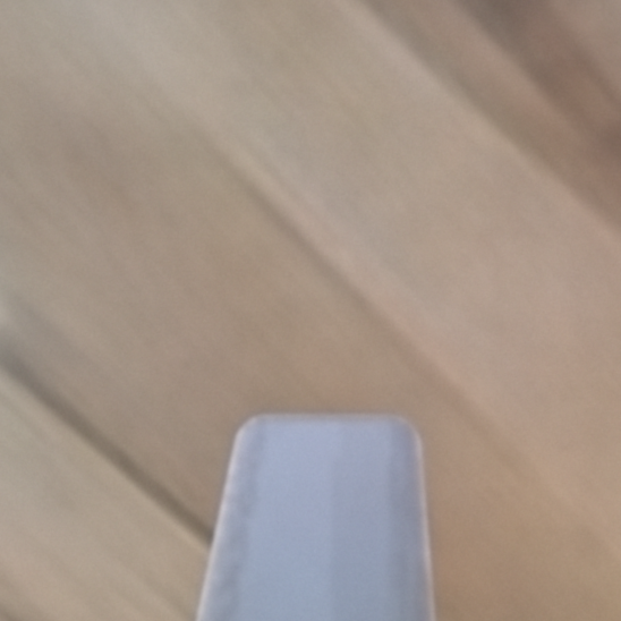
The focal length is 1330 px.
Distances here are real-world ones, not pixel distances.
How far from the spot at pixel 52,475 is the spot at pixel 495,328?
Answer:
8.5cm.
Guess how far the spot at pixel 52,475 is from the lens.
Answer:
24.5cm.
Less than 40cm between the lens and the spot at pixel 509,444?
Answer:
Yes.
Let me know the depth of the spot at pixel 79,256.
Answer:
22.9cm.
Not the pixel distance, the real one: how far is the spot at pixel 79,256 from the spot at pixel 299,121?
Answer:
4.5cm.
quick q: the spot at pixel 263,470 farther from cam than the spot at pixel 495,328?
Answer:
No.
